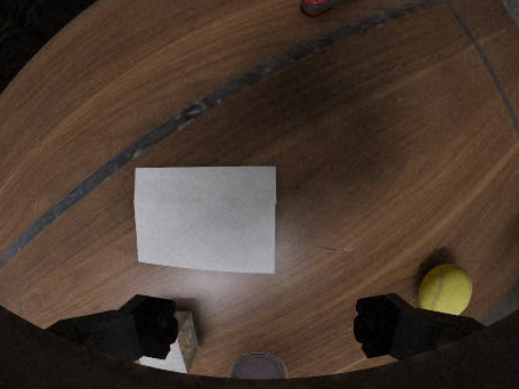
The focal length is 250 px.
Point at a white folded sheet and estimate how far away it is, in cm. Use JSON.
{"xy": [236, 246], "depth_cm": 24.2}
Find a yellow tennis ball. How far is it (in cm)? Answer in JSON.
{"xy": [447, 298], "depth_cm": 17.9}
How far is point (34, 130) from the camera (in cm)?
25.5
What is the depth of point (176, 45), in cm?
25.5
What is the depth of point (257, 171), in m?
0.244
